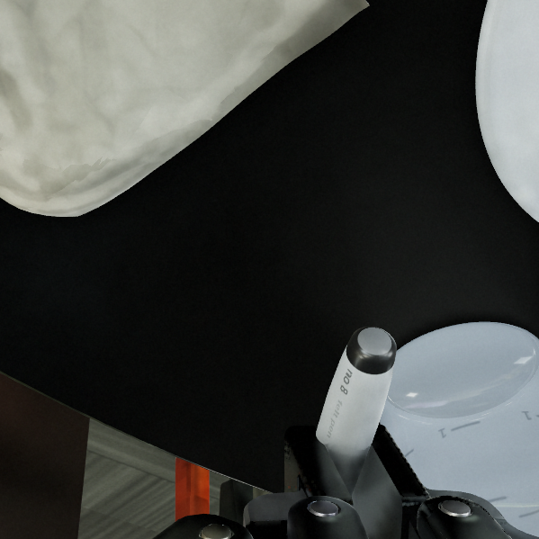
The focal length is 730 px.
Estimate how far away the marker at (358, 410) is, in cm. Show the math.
Physical size ≈ 1.1 cm
Opposite edges: (325, 399), (380, 417)
Size in the image = √((380 - 325)² + (417 - 399)²) = 58 px
Depth = focal length × physical size / size in the image = 730 × 1.1 / 58 = 13.8 cm
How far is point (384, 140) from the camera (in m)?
0.213
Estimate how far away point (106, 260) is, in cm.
24.3
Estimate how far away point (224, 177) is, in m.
0.220
